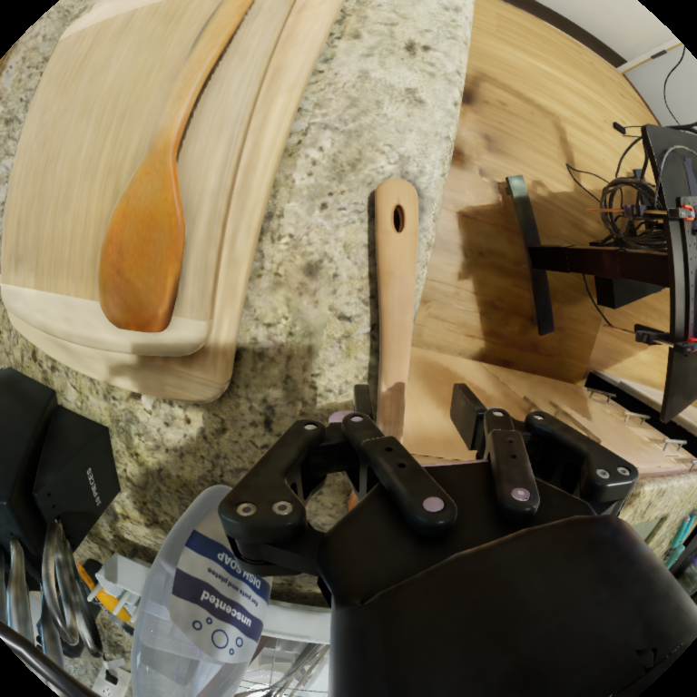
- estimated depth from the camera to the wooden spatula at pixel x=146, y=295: 18.1 centimetres
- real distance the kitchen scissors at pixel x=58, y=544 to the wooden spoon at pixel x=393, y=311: 33.4 centimetres
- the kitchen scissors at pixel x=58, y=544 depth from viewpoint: 13.8 centimetres
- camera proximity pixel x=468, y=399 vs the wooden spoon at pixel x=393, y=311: Pixel x=468, y=399
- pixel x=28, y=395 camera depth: 21.3 centimetres
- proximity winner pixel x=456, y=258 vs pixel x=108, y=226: Pixel x=108, y=226
